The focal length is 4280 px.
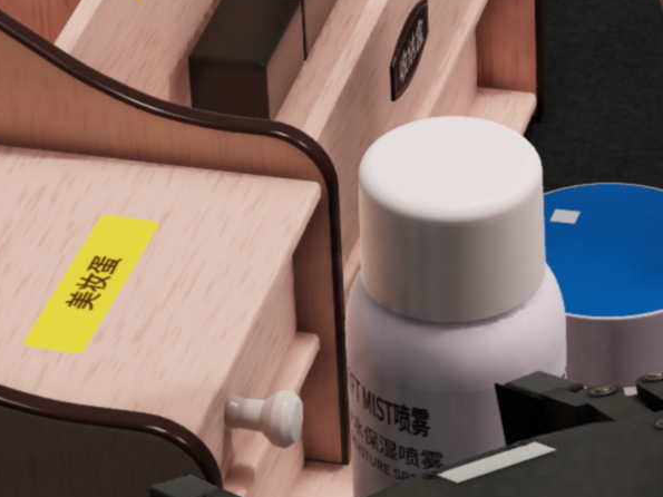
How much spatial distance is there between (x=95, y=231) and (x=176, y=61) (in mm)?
114

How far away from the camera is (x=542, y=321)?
32.64 inches

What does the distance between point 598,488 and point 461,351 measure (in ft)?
0.448

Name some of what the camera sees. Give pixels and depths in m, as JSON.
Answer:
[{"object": "black lipstick tube", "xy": [259, 57], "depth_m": 1.011}]

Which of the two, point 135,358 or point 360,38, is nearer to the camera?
point 135,358

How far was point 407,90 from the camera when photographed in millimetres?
1010

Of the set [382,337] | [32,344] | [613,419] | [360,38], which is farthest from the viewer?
[360,38]

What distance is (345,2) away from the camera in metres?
1.068

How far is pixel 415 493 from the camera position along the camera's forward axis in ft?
2.312

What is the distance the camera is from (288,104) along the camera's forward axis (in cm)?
103.0

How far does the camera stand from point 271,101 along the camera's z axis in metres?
1.017

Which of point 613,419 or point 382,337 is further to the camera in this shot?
point 382,337

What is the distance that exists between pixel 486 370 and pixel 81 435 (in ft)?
0.268

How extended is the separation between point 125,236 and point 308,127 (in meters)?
0.052

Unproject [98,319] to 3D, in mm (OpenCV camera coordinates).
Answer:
(-48, 15, 888)

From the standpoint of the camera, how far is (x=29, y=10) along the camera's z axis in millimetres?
1026

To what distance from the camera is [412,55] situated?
39.65 inches

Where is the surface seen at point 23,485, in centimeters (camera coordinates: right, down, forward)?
(-6.1, 4.7, 85.2)
